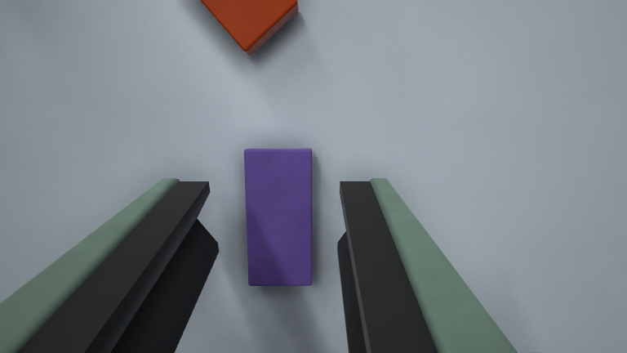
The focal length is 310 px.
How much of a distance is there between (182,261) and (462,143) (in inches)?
3.49

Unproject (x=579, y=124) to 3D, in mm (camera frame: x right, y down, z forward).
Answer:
(85, -17, 101)

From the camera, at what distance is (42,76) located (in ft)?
0.318

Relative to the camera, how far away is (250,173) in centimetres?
9.5

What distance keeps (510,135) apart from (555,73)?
0.89 inches

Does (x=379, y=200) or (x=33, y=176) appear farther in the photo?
(x=33, y=176)

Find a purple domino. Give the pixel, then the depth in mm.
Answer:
[268, 250], 99 mm

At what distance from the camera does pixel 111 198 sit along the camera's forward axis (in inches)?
4.06

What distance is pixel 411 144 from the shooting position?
101mm

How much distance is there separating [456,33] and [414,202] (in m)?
0.054

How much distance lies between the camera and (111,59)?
9.6 centimetres

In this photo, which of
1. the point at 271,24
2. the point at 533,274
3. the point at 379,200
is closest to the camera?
the point at 379,200

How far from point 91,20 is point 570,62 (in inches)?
5.80

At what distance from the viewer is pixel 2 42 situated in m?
0.095

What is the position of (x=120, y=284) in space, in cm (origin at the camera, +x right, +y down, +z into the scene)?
(-2.8, 1.6, 4.5)

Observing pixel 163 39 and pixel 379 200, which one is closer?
pixel 379 200

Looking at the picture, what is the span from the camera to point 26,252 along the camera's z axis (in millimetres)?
106

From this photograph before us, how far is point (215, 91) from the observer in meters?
0.098
